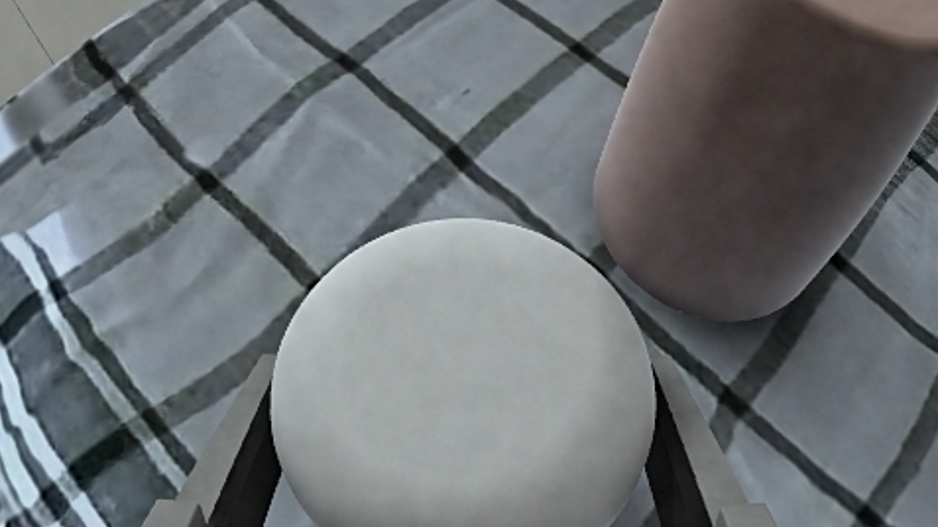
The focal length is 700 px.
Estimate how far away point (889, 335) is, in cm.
19.2
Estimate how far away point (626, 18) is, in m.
0.242
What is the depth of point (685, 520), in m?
0.092
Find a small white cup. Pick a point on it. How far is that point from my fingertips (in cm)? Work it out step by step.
Where the fingertips would meet: pixel (465, 389), depth: about 13.2 cm
Small white cup: pixel (455, 339), depth: about 10.3 cm
Forward = object depth - fingertip depth = 10.3 - 13.2 = -2.9 cm
Right of the fingertips: about -0.1 cm
Down from the fingertips: about -1.3 cm
Distance = sqrt(forward^2 + right^2 + down^2) = sqrt((-2.9)^2 + (-0.1)^2 + (-1.3)^2) = 3.2 cm
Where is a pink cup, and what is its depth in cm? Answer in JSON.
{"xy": [807, 8], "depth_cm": 10.2}
